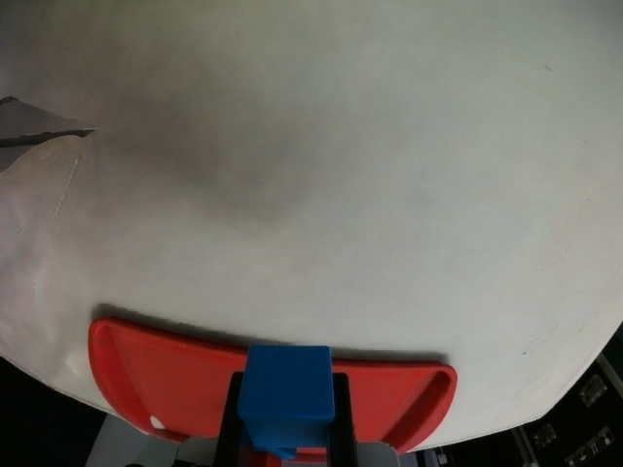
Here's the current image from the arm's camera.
am i right that the small blue block @ (289, 415) is further from camera than the point at (108, 206)
Write 1 for yes and 0 for no.
0

Is the point at (602, 126) less than 8.9 cm from the camera? Write 1 for yes and 0 for no.
0

So how far away from us is the point at (214, 371) in this picture? Answer in centimeters. A rough figure will do.
roughly 23 cm

What's the z-distance of the point at (391, 330) from the camera? Answer in centimeters. A rough figure will do.
roughly 22 cm

How far does the point at (108, 206) sit from the small blue block @ (289, 415)? Answer in centimeters. A rough figure will do.
roughly 18 cm

Of the point at (370, 189) and the point at (228, 45), which lies nearer to the camera?
the point at (228, 45)

Can you measure the point at (228, 45) to the point at (286, 170)? Answer in centimeters. A rough figure will do.
roughly 8 cm

